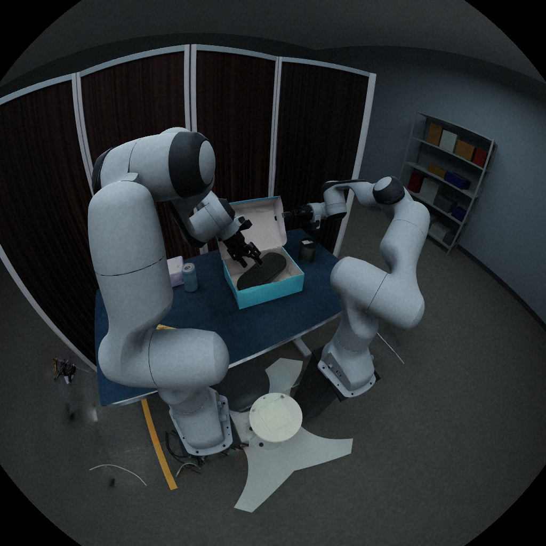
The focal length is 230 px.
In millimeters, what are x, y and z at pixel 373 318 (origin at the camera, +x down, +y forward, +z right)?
(123, 581, 275)

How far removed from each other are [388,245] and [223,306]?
64.6cm

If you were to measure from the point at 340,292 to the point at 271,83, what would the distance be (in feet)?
3.83

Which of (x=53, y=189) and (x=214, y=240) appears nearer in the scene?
(x=53, y=189)

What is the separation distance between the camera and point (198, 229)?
64.5cm

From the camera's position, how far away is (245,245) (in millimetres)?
825

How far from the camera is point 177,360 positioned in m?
0.32

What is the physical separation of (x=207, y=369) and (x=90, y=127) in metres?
1.14

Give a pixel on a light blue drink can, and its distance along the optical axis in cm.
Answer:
(187, 270), 87.0 cm

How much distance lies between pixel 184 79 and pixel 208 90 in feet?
0.42

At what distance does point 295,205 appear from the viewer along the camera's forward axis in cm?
149.8

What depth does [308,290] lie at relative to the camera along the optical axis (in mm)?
987

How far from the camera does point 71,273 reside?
0.88m

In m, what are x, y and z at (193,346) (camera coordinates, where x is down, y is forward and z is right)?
(0.117, 0.336, -0.125)

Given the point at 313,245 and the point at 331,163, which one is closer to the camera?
the point at 313,245

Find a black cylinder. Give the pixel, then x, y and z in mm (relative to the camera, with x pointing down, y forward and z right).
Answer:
(307, 244), at (-135, 1077, 166)

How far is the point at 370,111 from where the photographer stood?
1039 mm

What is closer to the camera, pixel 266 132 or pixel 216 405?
pixel 216 405

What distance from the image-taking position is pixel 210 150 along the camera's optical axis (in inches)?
11.34
